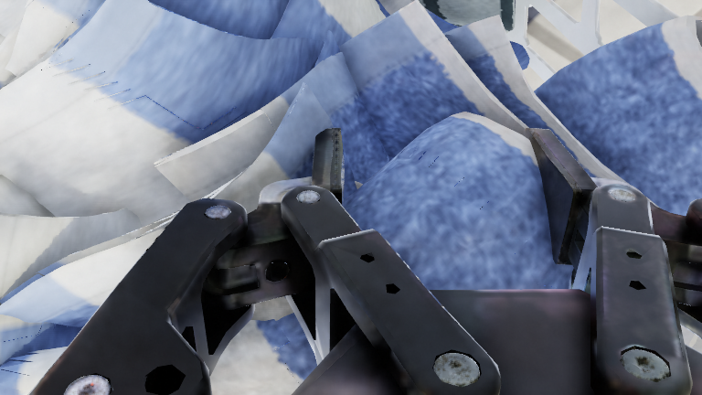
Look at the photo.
I'm trying to aim at the point at x=502, y=88 — tell me the sideways and up/down shift. -> right by 2.3 cm and up by 1.6 cm
How far do I shift left or right to line up with the point at x=64, y=23? -> left by 10.3 cm
Tell me the sideways offset of the point at x=625, y=115 relative to the end effector. -> right by 6.2 cm
Does the TCP fall short of the point at x=64, y=23 after 3 cm along its heading? True or false? -> false
The point at x=64, y=23 - up or down from the gripper's centerline in the wrist image? -> up
